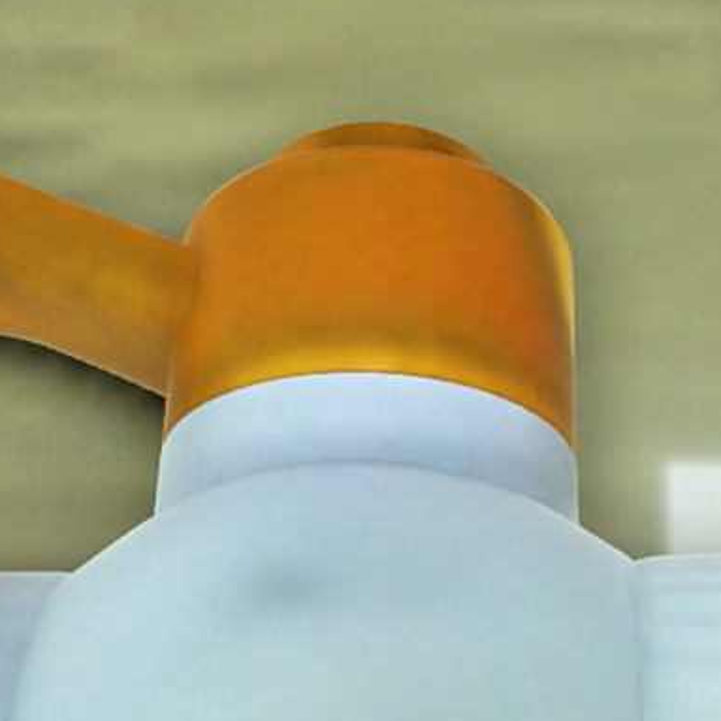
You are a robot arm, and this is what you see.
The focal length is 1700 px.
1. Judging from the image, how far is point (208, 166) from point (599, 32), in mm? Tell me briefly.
Straight line: 34 millimetres.
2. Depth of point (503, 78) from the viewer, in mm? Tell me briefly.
Roughly 140 millimetres from the viewpoint.
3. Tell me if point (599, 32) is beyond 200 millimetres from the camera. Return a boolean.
false
